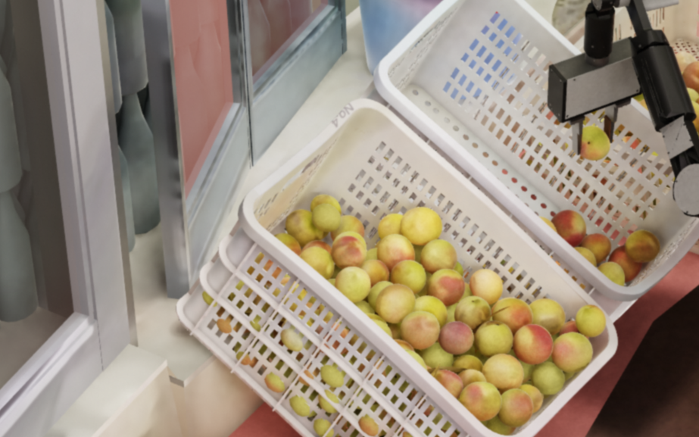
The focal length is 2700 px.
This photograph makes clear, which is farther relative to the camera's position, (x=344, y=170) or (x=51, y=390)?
(x=344, y=170)

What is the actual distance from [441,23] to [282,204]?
1.454ft

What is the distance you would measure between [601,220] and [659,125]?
2.204 ft

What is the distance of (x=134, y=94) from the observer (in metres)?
4.11

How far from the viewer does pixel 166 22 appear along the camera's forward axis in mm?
3794

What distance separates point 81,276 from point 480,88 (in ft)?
2.81

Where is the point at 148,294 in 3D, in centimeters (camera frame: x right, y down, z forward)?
(-30.6, 11.6, 410.4)

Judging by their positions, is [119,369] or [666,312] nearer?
[119,369]

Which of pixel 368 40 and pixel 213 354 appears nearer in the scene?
pixel 213 354

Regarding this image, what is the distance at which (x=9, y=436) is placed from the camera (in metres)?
3.71

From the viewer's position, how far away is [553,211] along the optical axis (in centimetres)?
439.1

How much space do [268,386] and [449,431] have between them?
0.31m

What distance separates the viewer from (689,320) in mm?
4289

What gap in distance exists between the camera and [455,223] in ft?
13.19

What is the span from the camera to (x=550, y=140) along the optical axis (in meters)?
4.33

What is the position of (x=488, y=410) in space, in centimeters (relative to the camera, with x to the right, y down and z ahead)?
(19.6, 26.9, 379.5)

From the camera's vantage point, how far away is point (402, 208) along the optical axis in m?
4.12
